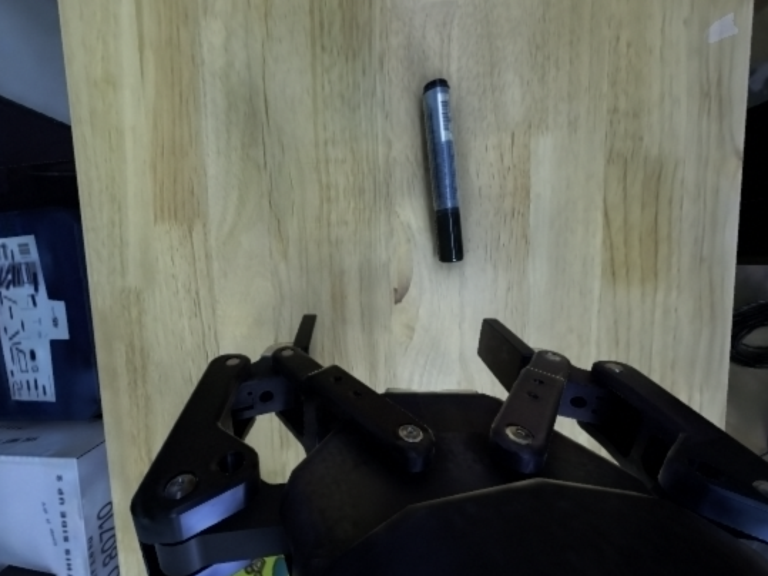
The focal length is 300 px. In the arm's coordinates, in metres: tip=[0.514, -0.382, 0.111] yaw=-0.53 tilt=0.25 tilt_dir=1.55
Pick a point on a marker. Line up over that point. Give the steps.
Marker: at (438, 116)
Where the gripper would land: (391, 304)
Gap right in the image ~ 0.027 m
Gap up in the image ~ 0.135 m
Image right, in the arm's axes = (cos(yaw), sin(yaw)) = (cos(-0.53), sin(-0.53)) = (0.863, -0.506)
Image up, in the arm's axes = (-sin(yaw), cos(yaw)) = (0.506, 0.863)
Move = gap right * image right + gap up * image up = 0.027 * (0.863, -0.506) + 0.135 * (0.506, 0.863) = (0.092, 0.103) m
Goal = tip + move = (0.514, -0.382) + (0.092, 0.103) = (0.606, -0.279) m
Distance to move = sqrt(0.092**2 + 0.103**2) = 0.138 m
Lined up already (within 0.02 m)? 0.138 >= 0.02, so no
